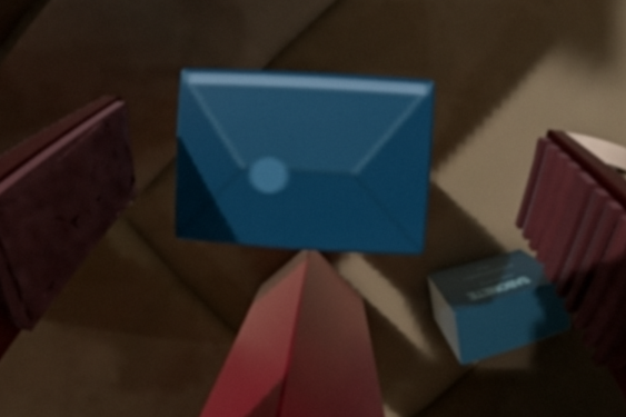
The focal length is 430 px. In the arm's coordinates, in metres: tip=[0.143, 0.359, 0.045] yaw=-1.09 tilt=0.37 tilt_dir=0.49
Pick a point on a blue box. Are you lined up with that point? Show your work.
Blue box: at (289, 174)
Going straight down, the gripper lands at: (331, 163)
Gap right in the picture ≈ -0.009 m
Gap up in the picture ≈ -0.003 m
Picture right, in the arm's axes = (cos(yaw), sin(yaw)) = (cos(-1.09), sin(-1.09)) = (0.462, -0.887)
Picture up, in the arm's axes = (-sin(yaw), cos(yaw)) = (0.887, 0.462)
Move = gap right · picture right + gap up · picture up = -0.009 · (0.462, -0.887) + (-0.003) · (0.887, 0.462) = (-0.007, 0.007) m
New position = tip + move = (0.143, 0.359) + (-0.007, 0.007) = (0.136, 0.366) m
Distance to move = √((-0.007)² + 0.007²) = 0.010 m
Lined up (within 0.02 m)? 0.010 < 0.02, so yes
